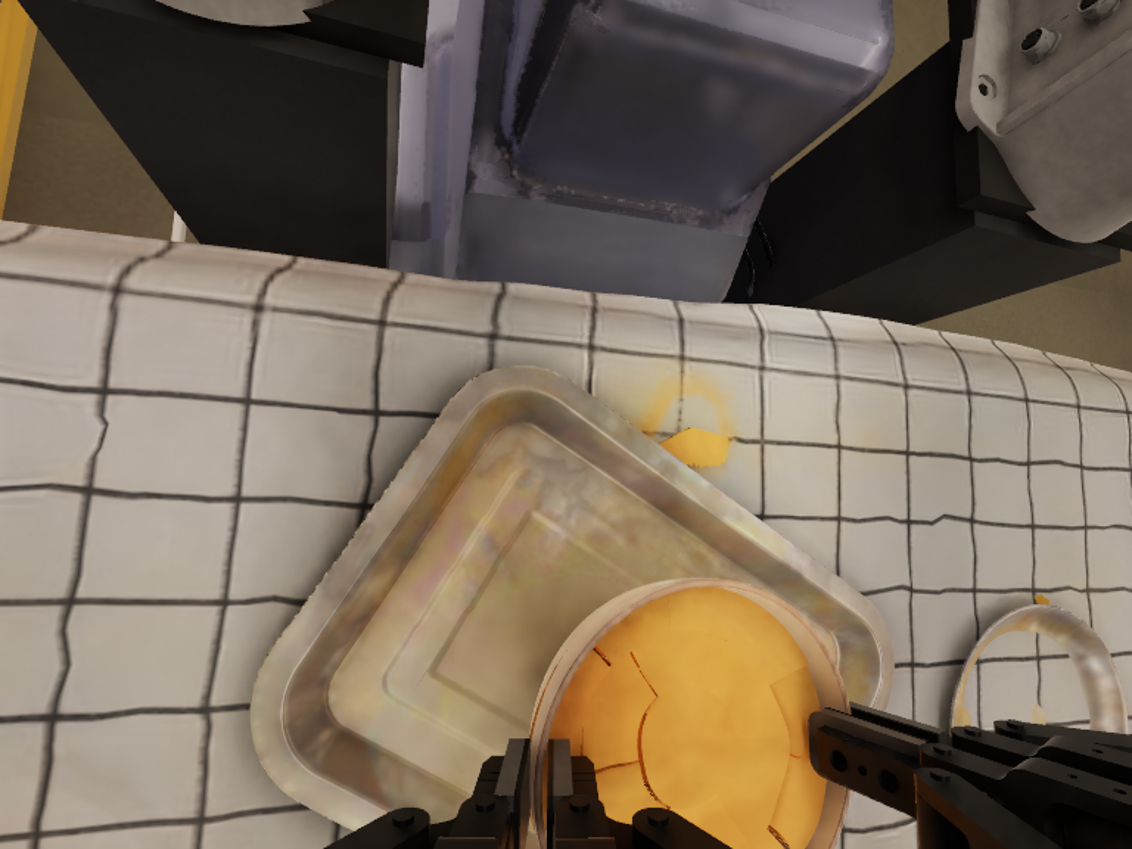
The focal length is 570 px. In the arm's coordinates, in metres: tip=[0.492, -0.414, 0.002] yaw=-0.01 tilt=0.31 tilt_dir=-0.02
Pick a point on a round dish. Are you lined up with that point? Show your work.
Round dish: at (1094, 652)
Spot straight below the gripper: (533, 771)
Offset right in the picture ≈ 0.360 m
Offset up in the picture ≈ -0.007 m, after correcting for the viewing angle (in raw pixels, the point is above the landing spot)
Picture right, in the arm's axes = (cos(yaw), sin(yaw)) = (cos(-0.01), sin(-0.01)) = (1.000, -0.010)
Picture up, in the arm's axes = (-sin(yaw), cos(yaw)) = (0.010, 1.000)
Move = offset right × picture right + offset up × picture up = 0.360 × (1.000, -0.010) + (-0.007) × (0.010, 1.000) = (0.360, -0.011) m
New position = tip + move = (0.492, -0.414) + (0.360, -0.011) = (0.852, -0.425) m
Length of the move = √(0.360² + (-0.011)²) = 0.360 m
Lined up (within 0.02 m)? 0.360 ≥ 0.02, so no
